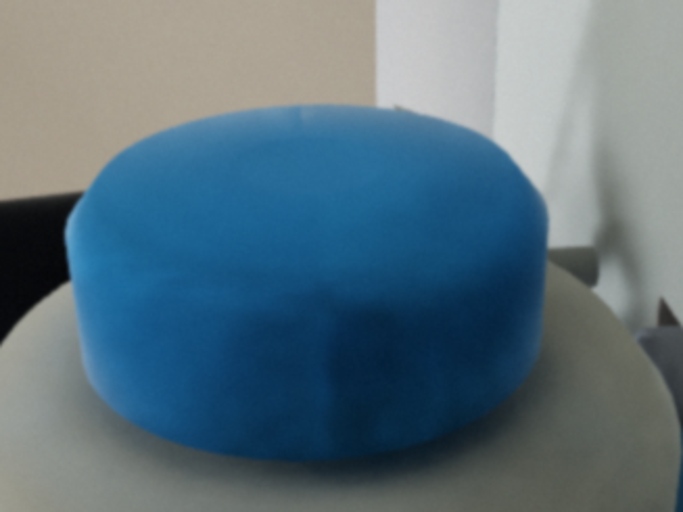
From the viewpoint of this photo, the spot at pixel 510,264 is 12.2 centimeters away.
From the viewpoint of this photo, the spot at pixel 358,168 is 13.5 centimeters away.
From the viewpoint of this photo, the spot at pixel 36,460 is 12.7 centimeters away.
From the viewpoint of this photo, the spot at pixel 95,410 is 13.6 centimeters away.
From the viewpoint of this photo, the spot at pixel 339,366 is 11.4 centimeters away.
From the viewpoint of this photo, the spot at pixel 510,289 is 12.2 centimeters away.
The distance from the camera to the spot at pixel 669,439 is 13.7 centimeters.
